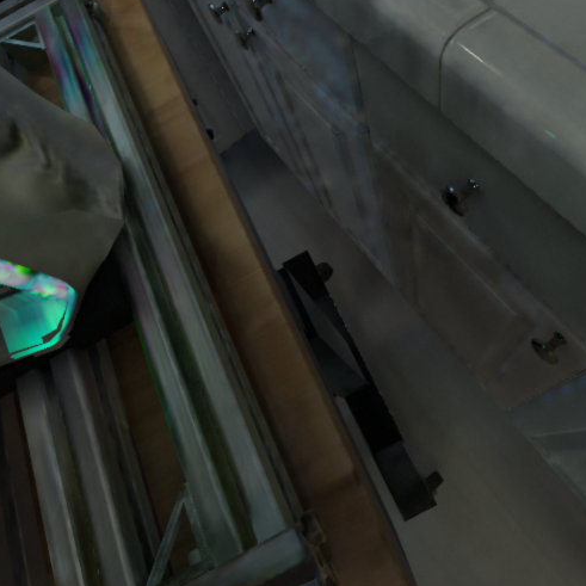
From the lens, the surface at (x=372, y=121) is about 47.8 centimetres away.
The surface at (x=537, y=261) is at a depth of 36.5 centimetres.
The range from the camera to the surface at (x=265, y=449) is 25.3 centimetres.
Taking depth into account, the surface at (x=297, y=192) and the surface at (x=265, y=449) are 116.6 centimetres apart.
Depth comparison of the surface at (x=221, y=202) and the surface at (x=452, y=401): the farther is the surface at (x=452, y=401).
